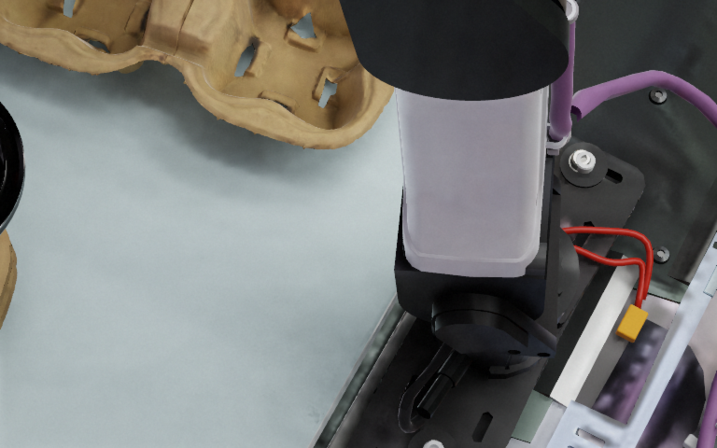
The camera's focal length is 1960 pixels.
I want to know how far the spot at 707,215 is from the camera. In cm, please. Round it. Don't use digits. Answer: Ninety-seven centimetres.
How much distance lies between the spot at 535,323 and the spot at 707,215, point to point (cm)? Round it. Don't use digits. Answer: Seventeen centimetres.
The spot at 622,159 and the spot at 435,391: distance (cm)? Round it. Don't use digits. Answer: Sixteen centimetres.
Give me the range from the camera to the spot at 622,159. In cm, please. Round it. Don't use digits. Answer: Ninety-eight centimetres.
